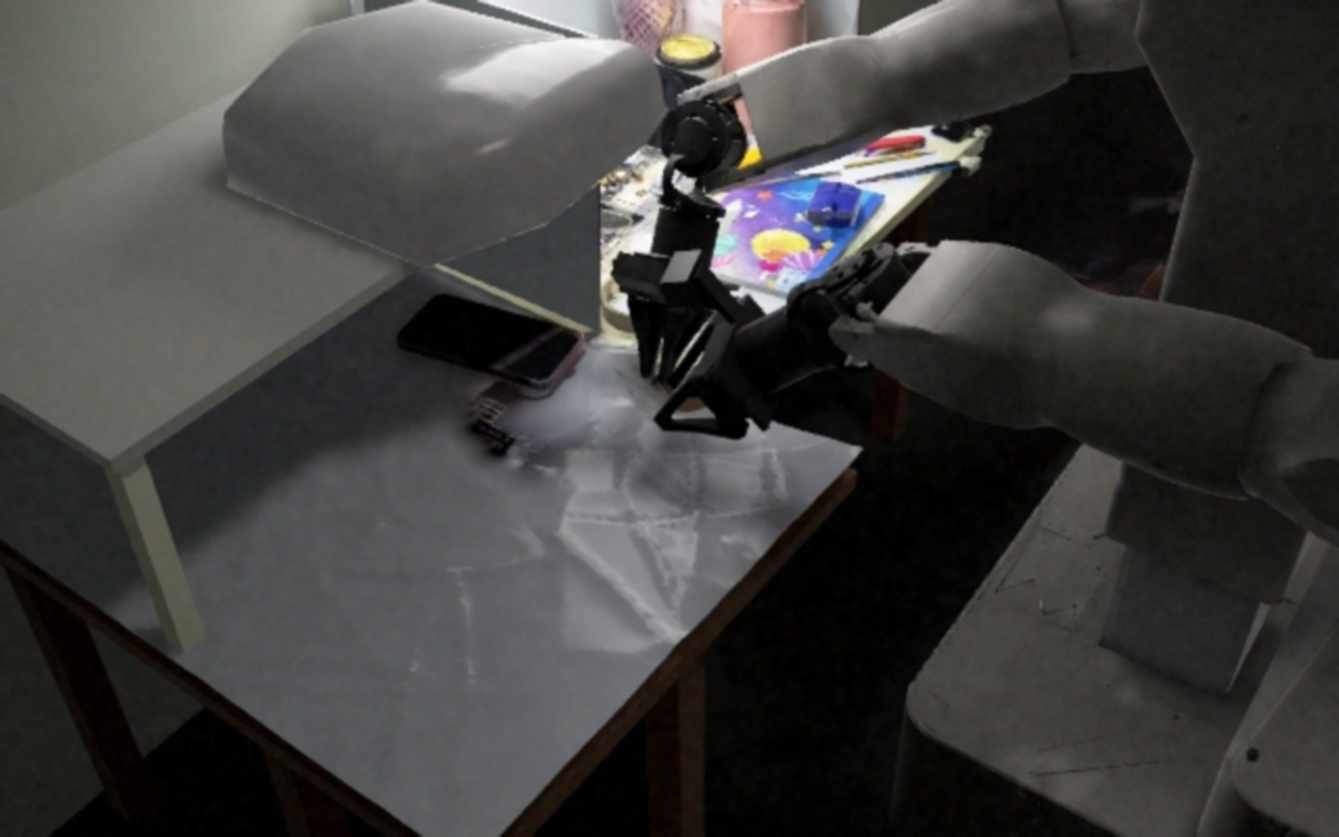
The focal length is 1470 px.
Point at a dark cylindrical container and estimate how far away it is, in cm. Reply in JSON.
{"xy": [676, 47], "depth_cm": 165.8}
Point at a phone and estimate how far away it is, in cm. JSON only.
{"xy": [503, 354], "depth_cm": 134.9}
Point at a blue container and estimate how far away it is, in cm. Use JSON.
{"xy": [825, 204], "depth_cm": 152.2}
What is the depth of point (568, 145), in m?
1.133
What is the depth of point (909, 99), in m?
1.258
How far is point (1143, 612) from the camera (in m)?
1.348
